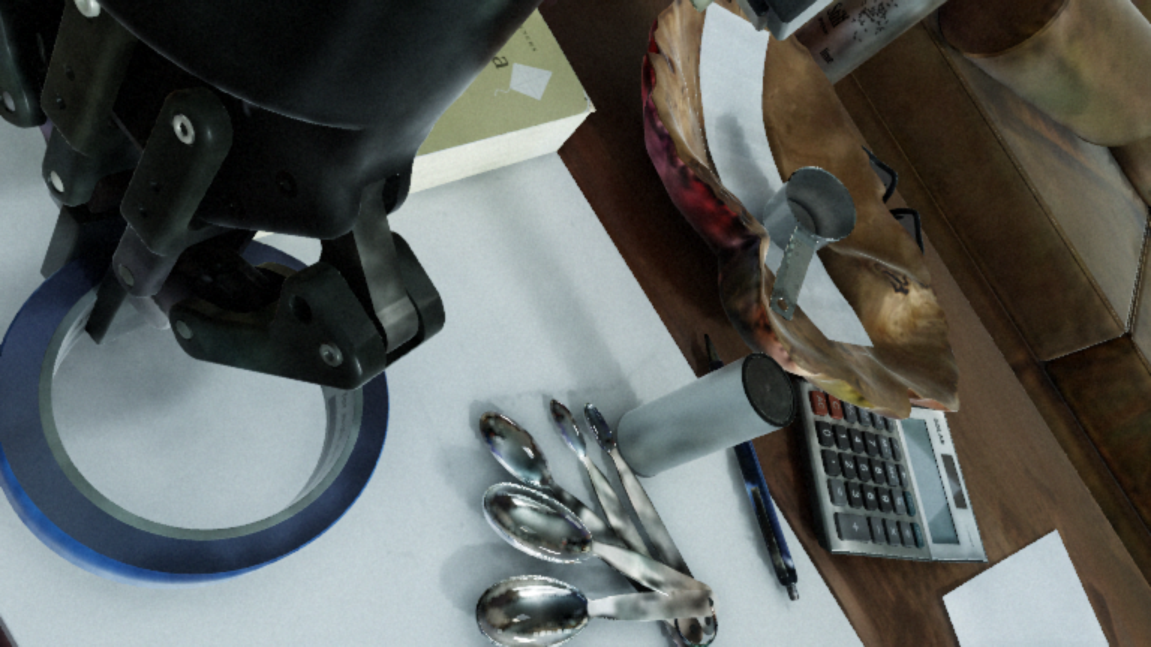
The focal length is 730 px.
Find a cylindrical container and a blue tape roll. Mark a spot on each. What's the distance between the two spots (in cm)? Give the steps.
Cylindrical container: at (762, 391), depth: about 28.9 cm
Blue tape roll: at (30, 477), depth: about 16.0 cm
Gap across the image: about 19.4 cm
Depth gap = 28.9 - 16.0 = 12.9 cm
Straight-line distance = sqrt(gap across the image^2 + depth gap^2) = sqrt(19.4^2 + 12.9^2) = 23.3 cm
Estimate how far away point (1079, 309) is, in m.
1.034
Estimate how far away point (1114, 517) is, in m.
1.108
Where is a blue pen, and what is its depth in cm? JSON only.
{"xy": [765, 520], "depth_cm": 36.9}
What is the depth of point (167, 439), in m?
0.229
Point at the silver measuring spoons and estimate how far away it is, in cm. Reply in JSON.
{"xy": [667, 596], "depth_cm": 31.0}
